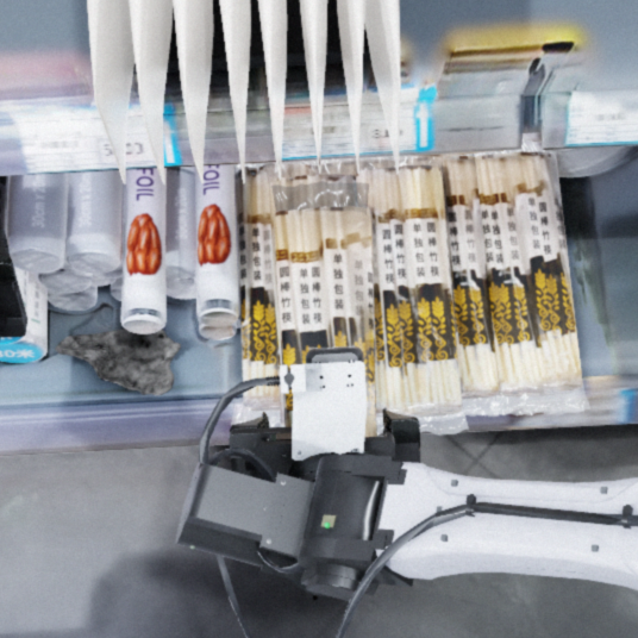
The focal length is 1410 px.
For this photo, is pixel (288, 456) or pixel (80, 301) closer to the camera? pixel (288, 456)
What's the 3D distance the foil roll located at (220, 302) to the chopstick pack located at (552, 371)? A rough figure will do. 28 centimetres
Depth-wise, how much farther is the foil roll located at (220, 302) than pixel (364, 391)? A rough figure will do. 18 centimetres
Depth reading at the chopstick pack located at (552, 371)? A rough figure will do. 118 centimetres
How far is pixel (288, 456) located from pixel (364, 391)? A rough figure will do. 8 centimetres
